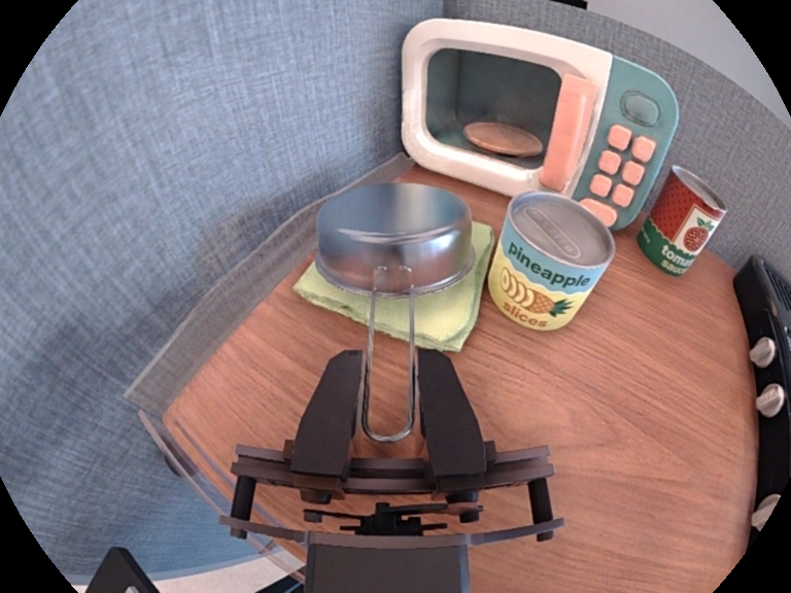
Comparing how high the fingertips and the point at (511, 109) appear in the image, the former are lower.
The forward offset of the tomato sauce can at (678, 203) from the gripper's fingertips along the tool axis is 4 inches.
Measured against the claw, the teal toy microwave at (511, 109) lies right.
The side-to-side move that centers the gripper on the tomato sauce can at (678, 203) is 9 inches right.
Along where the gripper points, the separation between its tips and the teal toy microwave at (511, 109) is 7 inches.
